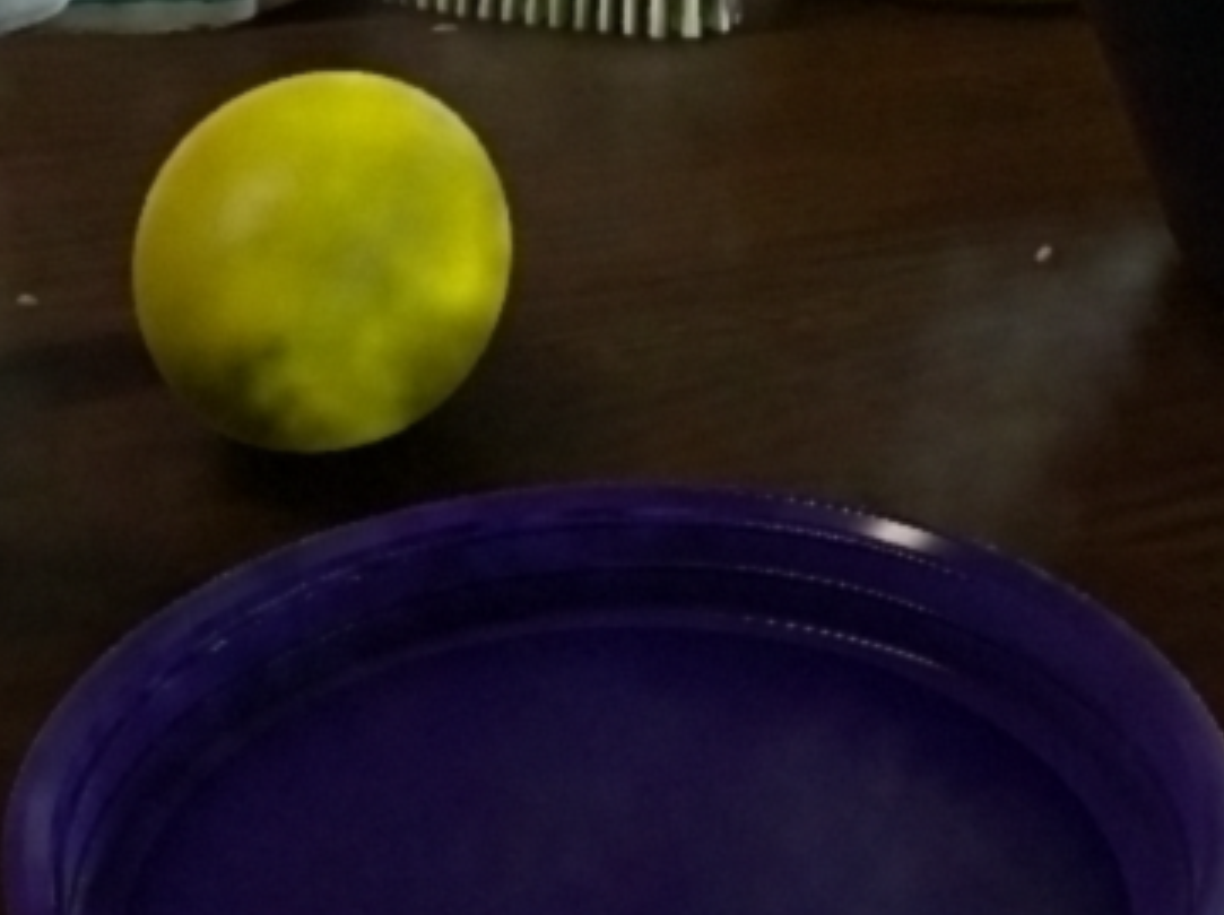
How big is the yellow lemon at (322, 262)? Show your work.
Real size ~ 4.5 cm
Edges: (322, 71), (322, 449)
Size in the image = 449 - 71 = 378 px
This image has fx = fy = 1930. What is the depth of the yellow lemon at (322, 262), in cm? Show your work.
Depth = focal length * real size / size in the image = 1930 * 4.5 / 378 = 23.0 cm
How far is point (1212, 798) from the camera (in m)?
0.15
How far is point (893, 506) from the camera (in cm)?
22.4
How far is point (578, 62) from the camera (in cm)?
42.2
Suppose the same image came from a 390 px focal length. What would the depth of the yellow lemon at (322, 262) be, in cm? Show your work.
Depth = focal length * real size / size in the image = 390 * 4.5 / 378 = 4.6 cm
